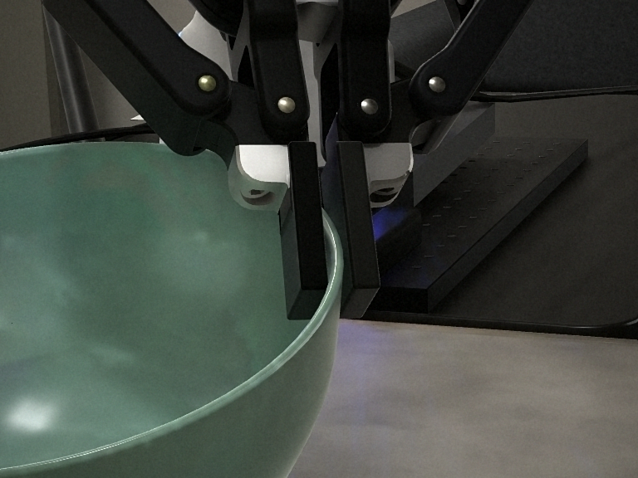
Give me the depth of the spot at pixel <292, 110>. Answer: 39.7 cm
Checking: how far is the spot at pixel <524, 258> from my camera right now? Answer: 110.3 cm
For this image, determine the depth of the spot at pixel <488, 203>. Answer: 118.9 cm
Checking: how far is the spot at pixel <309, 60> from the spot at pixel <488, 203>? Answer: 16.9 cm
From this vantage point, how far off is the spot at pixel <268, 406>? Answer: 35.5 cm
Say which is more distant from the camera: the spot at pixel <309, 60> or the spot at pixel <478, 158>. Answer: the spot at pixel <478, 158>
What's the distance to the spot at pixel <358, 130> from the camera position? Answer: 40.1 cm
Length of the straight line joining the spot at pixel <478, 158> and the spot at pixel <358, 130>? Answer: 94.6 cm
